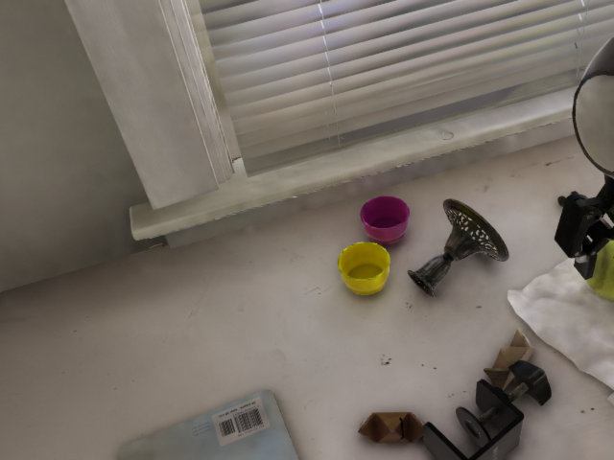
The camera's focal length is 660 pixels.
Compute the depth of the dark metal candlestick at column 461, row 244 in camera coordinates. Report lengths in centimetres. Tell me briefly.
It's 72.2 cm away.

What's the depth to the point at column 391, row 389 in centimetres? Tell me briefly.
The depth is 66.4 cm.

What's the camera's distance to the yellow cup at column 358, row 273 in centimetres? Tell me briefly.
Roughly 77.6 cm from the viewpoint.

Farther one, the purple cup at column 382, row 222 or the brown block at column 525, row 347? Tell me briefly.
The purple cup, I'd say.

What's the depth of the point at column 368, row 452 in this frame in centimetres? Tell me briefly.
Maybe 62.0 cm.

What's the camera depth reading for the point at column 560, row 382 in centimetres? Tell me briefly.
That's 64.2 cm.

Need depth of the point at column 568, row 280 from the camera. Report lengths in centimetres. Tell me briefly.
It's 72.5 cm away.

